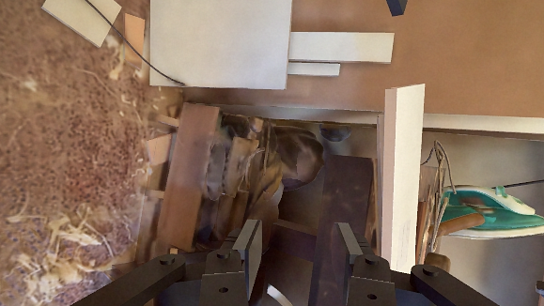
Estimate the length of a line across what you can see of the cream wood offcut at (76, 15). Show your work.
True size: about 8.5 cm
Edge pixels: (69, 27), (86, 1)
Size in the image = sqrt((86 - 69)^2 + (27 - 1)^2) = 31 px
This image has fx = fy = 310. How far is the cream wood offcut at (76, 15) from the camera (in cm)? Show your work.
Depth = focal length * true size / size in the image = 310 * 8.5 / 31 = 85.0 cm
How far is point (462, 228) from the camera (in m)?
0.75
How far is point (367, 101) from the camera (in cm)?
85.5
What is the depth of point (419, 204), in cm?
69.8
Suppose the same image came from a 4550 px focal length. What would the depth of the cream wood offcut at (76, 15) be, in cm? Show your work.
Depth = focal length * true size / size in the image = 4550 * 8.5 / 31 = 1247.6 cm
